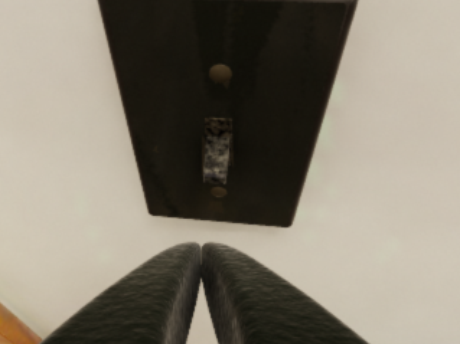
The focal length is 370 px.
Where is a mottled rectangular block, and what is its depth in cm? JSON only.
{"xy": [211, 169], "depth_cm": 12.1}
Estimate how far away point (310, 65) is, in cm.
10.4
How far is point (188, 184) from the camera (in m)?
0.153
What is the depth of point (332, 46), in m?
0.099
